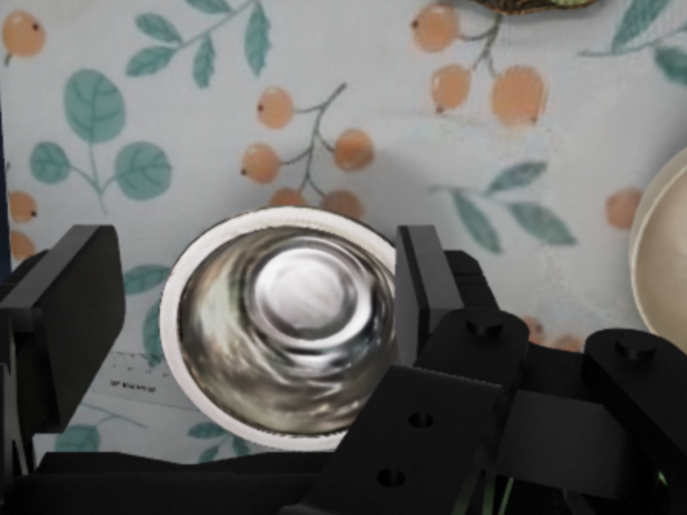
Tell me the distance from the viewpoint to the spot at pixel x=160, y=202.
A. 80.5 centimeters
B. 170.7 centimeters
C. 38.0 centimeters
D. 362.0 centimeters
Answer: C
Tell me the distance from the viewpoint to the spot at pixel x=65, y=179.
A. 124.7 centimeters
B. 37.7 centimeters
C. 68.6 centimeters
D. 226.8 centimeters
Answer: B
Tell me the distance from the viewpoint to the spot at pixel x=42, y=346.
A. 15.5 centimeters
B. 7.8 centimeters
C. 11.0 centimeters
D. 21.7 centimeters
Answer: C
